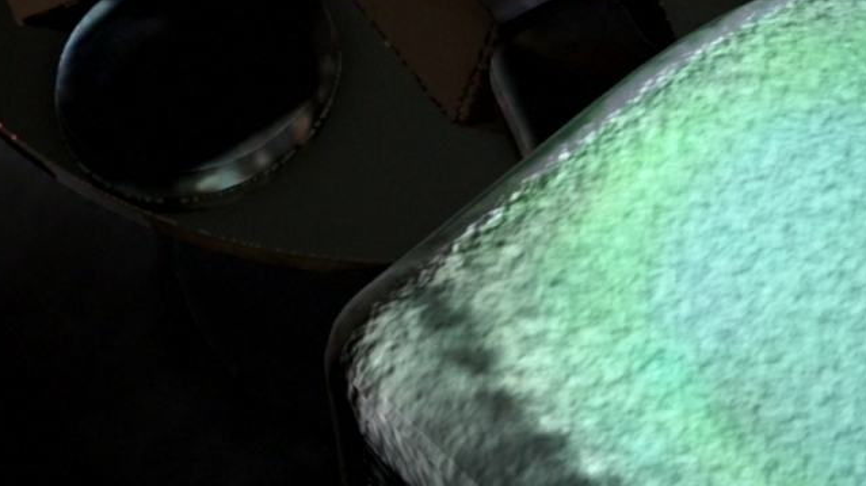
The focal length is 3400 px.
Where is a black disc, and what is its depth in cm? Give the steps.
Position in the image: (140, 81)
Endpoints: (58, 122), (335, 30)
Size in pixels = √((335 - 58)² + (122 - 30)²) = 292 px
Actual size ≈ 10.3 cm
Distance = focal length × actual size / size in pixels = 3400 × 10.3 / 292 = 119.9 cm
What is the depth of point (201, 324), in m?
1.551
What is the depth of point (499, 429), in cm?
64.9
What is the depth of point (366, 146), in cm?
119.9
